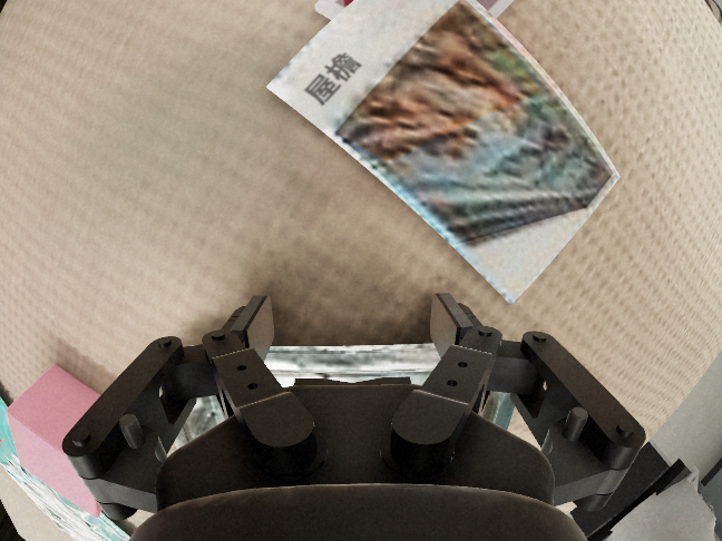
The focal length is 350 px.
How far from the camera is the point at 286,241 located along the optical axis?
15.0 cm

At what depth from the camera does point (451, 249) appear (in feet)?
0.50

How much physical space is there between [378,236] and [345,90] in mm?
64

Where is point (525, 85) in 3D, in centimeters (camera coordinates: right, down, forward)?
(7.3, -8.3, 12.7)

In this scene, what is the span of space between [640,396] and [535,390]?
7.49 inches

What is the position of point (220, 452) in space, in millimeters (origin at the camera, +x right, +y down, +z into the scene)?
(-29, 37, 60)

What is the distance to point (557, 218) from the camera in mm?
148

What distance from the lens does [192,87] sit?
12.6 centimetres

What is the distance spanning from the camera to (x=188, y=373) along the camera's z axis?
0.328 feet

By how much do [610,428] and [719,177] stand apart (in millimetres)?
231

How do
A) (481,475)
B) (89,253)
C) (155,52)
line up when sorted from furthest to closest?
(89,253) > (155,52) > (481,475)

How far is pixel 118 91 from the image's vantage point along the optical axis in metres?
0.12

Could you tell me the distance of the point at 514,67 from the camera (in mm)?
125

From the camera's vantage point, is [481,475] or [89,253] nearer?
[481,475]

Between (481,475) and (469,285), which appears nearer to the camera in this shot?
(481,475)

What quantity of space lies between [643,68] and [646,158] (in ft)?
0.17

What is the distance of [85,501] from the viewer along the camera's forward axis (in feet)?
0.45
